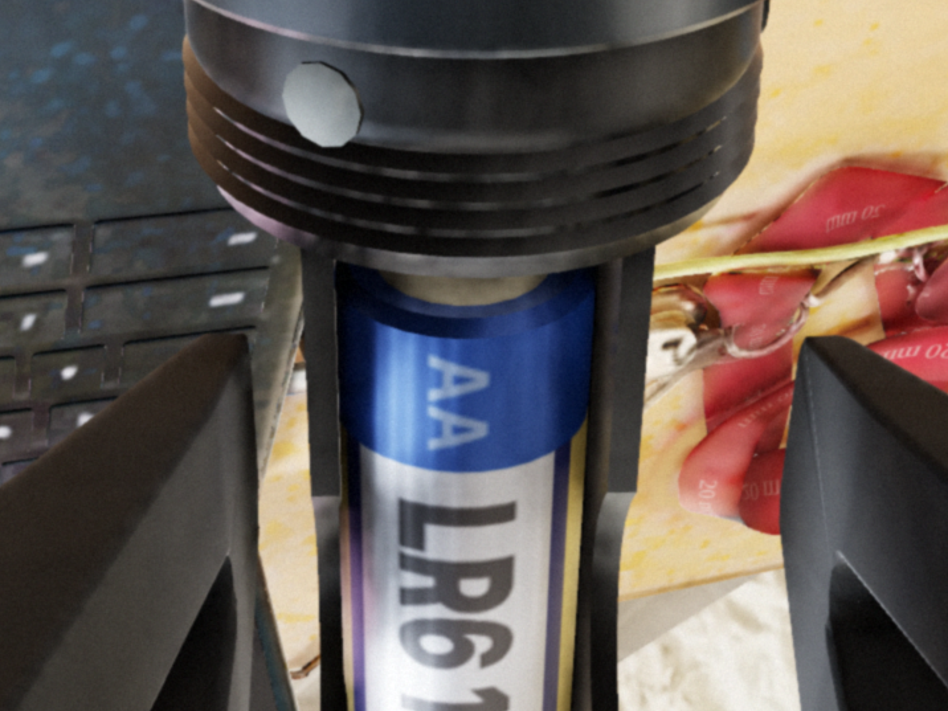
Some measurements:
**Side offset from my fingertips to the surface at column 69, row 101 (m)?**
left 0.072 m

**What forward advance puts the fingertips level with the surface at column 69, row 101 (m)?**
0.217 m

